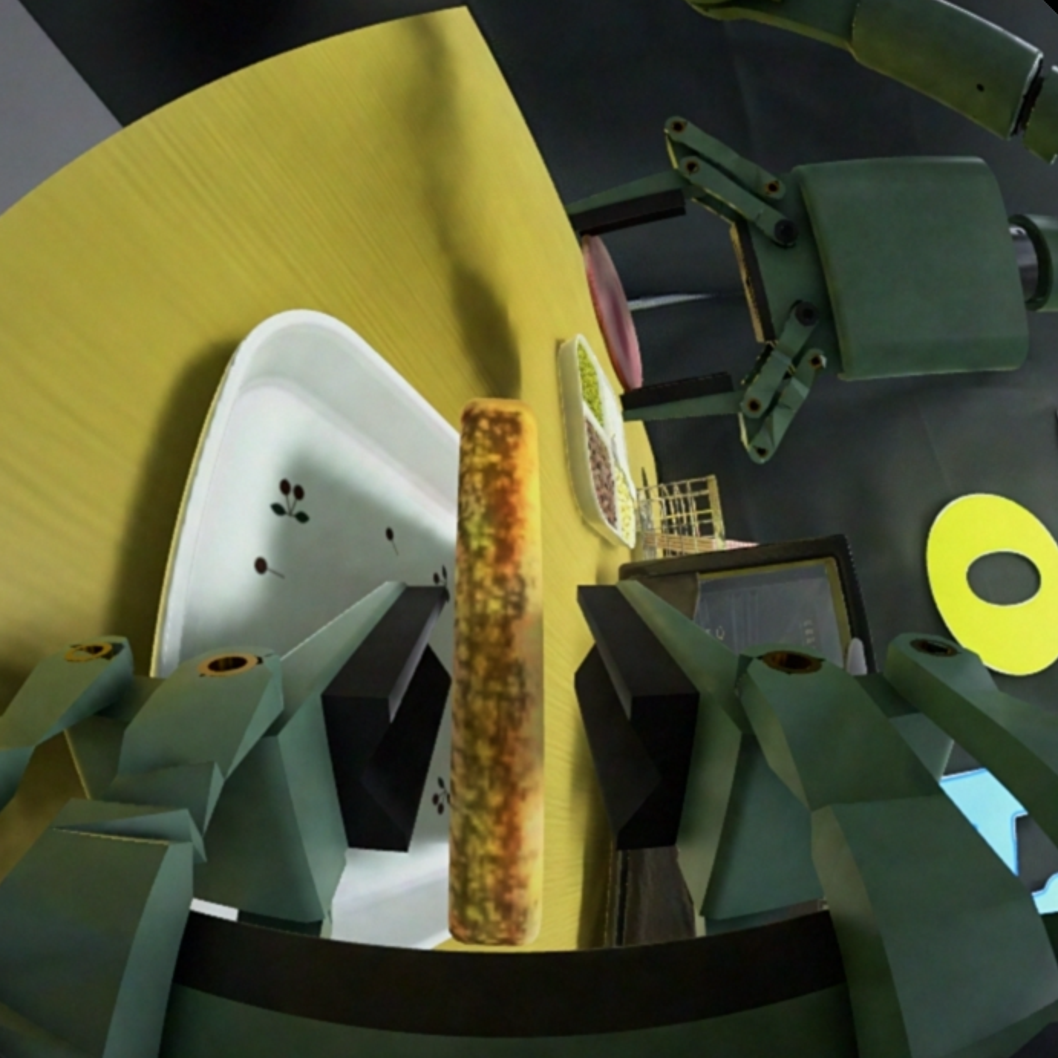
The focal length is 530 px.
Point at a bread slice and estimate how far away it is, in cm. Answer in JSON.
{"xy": [499, 830], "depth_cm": 7.6}
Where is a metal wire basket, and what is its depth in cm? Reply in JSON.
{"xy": [642, 548], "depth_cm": 54.5}
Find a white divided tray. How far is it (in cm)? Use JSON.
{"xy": [576, 467], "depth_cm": 36.4}
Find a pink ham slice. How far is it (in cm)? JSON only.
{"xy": [605, 274], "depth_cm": 22.3}
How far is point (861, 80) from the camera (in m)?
0.46
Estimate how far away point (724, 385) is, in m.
0.20
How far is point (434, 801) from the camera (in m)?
0.16
